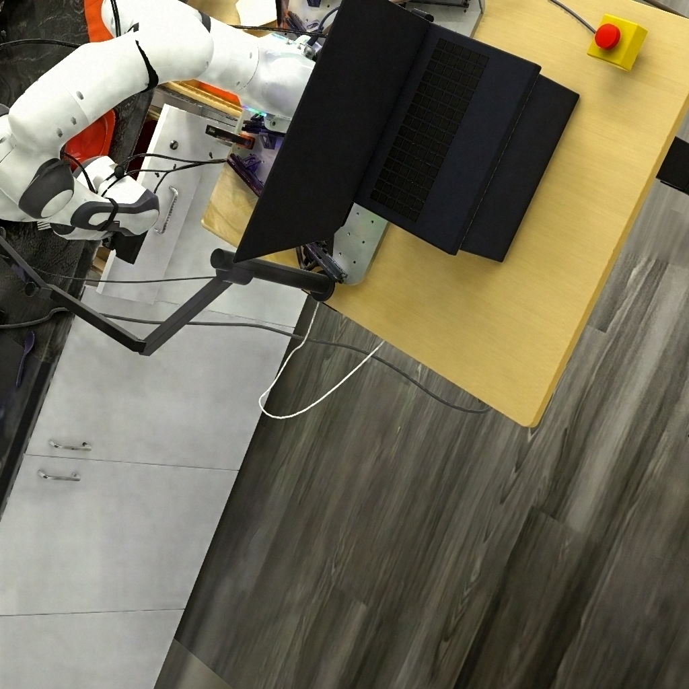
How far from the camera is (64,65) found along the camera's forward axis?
221.4 cm

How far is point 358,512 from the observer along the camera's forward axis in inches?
137.48

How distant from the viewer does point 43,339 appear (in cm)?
302.8

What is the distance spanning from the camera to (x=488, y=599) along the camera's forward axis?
126.37 inches

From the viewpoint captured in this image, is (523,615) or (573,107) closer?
(573,107)

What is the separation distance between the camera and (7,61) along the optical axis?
3249 mm

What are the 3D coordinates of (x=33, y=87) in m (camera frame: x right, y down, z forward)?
(-0.510, -0.423, 2.208)

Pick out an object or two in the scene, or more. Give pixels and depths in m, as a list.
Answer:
- emergency stop button [619, 50]: 2.063 m
- laptop [433, 106]: 2.161 m

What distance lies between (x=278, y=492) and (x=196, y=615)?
460 millimetres

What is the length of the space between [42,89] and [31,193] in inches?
6.87

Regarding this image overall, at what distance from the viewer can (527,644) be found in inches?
123.12

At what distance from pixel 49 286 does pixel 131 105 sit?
553 millimetres

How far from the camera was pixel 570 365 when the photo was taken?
123.84 inches

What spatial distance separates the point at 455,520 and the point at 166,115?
3.931 ft

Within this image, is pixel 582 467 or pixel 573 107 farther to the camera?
pixel 582 467

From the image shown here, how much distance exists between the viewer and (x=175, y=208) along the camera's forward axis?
10.016 ft

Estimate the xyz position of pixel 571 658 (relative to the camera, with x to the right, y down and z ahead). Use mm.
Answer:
(515, 712, 3050)

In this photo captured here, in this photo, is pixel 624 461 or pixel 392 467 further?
pixel 392 467
